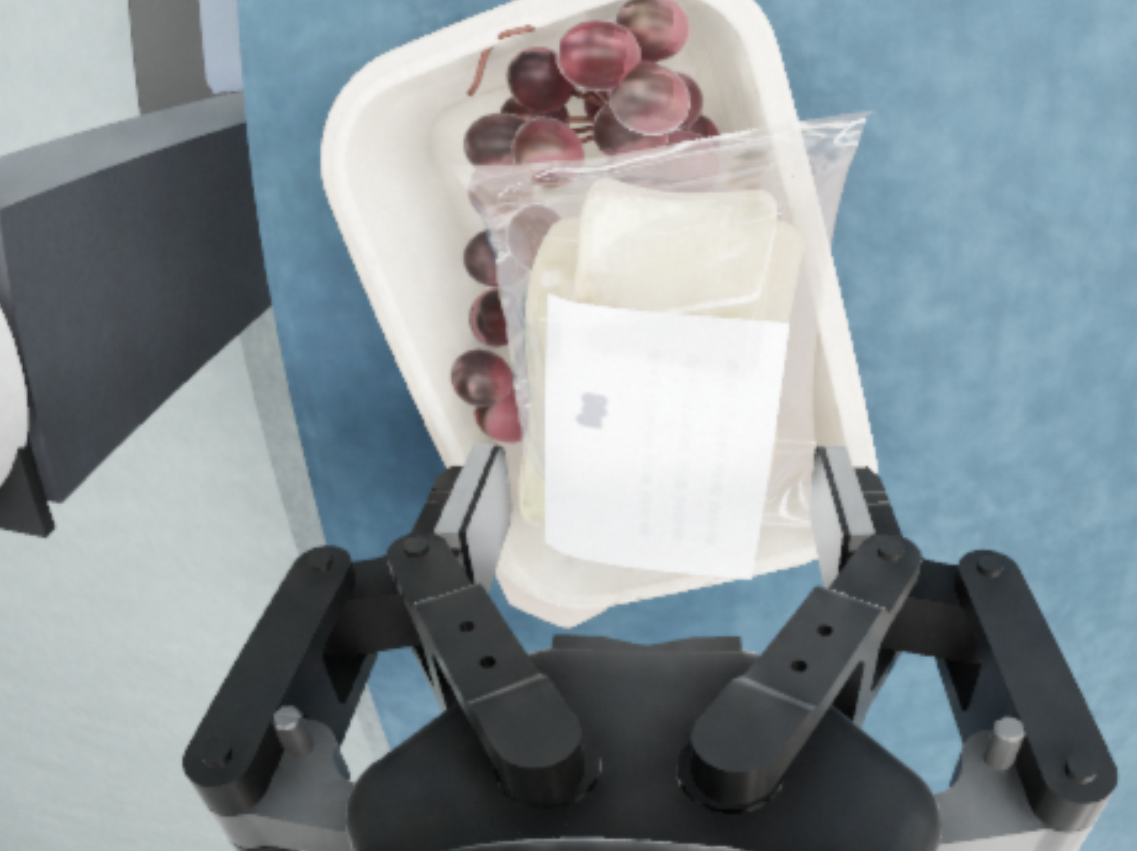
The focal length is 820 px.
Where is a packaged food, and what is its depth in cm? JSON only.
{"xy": [637, 257], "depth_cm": 17.6}
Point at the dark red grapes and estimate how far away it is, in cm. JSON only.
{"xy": [607, 53], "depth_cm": 17.3}
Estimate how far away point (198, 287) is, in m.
0.435
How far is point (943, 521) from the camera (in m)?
0.323
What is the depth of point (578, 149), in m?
0.194
